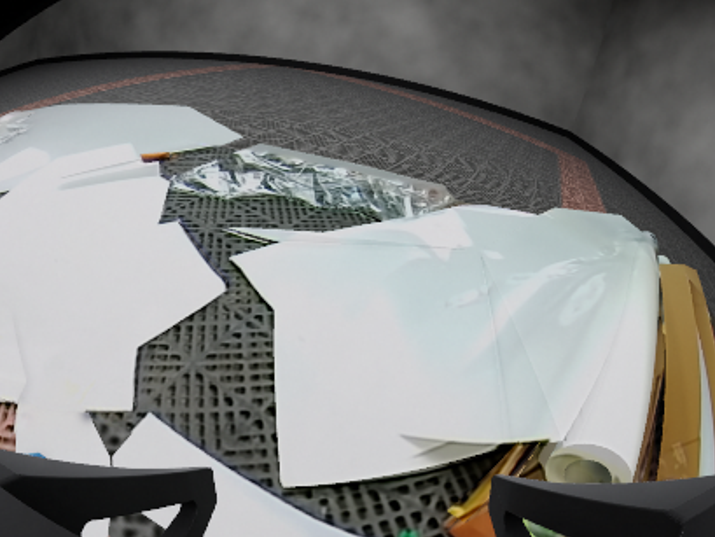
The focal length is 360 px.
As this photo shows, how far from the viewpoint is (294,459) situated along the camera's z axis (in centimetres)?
59.5

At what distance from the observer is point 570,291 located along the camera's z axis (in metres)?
0.84

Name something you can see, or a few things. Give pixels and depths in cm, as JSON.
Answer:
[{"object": "pale sheet", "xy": [173, 147], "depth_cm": 163.1}, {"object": "crumpled silver film", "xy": [313, 184], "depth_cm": 148.7}, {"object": "unrolled white film", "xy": [479, 284], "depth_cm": 95.4}, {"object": "long narrow box", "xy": [707, 434], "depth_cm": 48.9}]

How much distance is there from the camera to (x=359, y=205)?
1.41 metres

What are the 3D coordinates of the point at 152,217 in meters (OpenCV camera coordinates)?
(-0.731, -0.171, 1.119)

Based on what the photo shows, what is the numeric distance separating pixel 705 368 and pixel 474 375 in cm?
79.5

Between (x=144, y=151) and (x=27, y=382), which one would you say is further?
(x=144, y=151)

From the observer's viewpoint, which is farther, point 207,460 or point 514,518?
point 207,460

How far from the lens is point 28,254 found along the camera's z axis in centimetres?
82.4

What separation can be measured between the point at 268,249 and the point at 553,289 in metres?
0.84

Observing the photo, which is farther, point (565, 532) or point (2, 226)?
point (2, 226)

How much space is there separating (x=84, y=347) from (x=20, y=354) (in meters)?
0.20

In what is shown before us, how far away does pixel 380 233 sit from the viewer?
1180mm

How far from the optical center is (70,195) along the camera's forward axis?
112.2 cm

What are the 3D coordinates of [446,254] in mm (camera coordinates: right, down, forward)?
(279, -43, 1090)

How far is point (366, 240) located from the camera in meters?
1.11

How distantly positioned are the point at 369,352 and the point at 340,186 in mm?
892

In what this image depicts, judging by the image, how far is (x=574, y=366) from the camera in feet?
1.85
